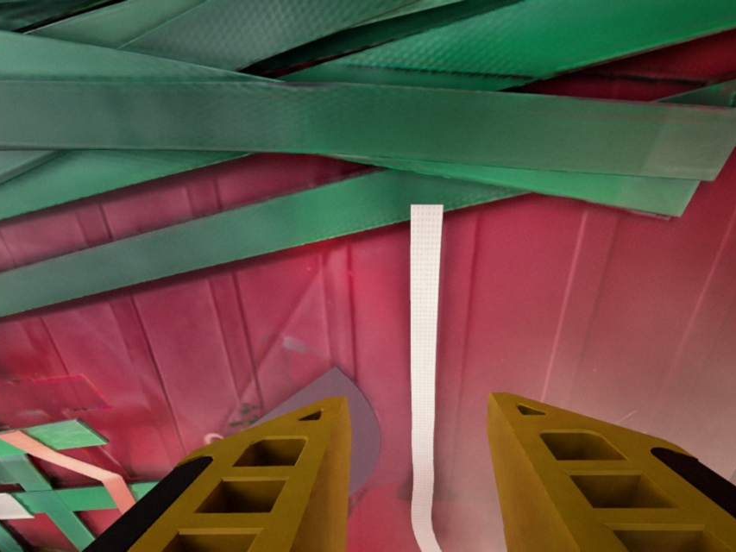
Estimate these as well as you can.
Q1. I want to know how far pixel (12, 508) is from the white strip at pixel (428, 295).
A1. 24.0 centimetres.

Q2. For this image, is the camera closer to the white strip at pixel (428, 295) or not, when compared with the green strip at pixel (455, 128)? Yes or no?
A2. No.

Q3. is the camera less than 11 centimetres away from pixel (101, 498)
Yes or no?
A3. No.

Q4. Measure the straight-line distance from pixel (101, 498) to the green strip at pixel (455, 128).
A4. 22.8 centimetres.

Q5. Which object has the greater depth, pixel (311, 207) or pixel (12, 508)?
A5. Pixel (12, 508).

